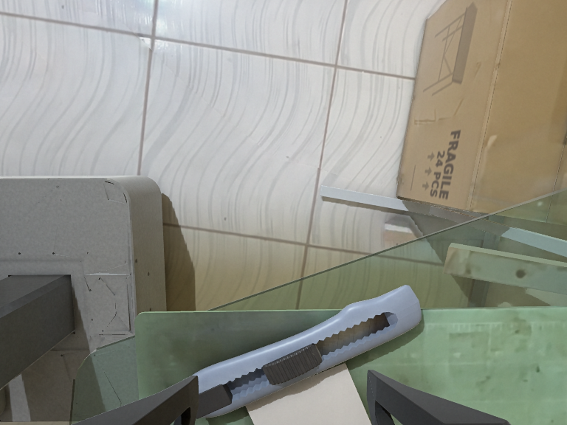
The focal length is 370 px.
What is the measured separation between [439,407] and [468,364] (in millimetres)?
139

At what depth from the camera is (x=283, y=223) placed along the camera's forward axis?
0.964 meters

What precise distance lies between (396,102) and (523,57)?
1.248 feet

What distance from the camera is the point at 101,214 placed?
2.353 feet

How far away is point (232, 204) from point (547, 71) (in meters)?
0.684

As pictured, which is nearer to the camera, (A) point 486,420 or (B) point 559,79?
(A) point 486,420

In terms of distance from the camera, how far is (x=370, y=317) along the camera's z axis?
21.2 cm

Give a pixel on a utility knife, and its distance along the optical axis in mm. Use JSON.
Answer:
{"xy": [337, 343], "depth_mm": 219}

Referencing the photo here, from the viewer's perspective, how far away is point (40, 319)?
0.641 metres

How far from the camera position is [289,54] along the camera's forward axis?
0.913 metres

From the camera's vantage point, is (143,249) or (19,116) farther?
(19,116)

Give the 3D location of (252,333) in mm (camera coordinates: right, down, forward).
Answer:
(-18, 73, 224)

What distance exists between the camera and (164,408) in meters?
0.126

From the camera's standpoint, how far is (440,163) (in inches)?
27.94

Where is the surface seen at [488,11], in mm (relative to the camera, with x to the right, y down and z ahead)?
(331, -325, 607)

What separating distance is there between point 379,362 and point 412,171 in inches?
27.53

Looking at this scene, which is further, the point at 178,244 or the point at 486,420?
the point at 178,244

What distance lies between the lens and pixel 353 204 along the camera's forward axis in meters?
0.960
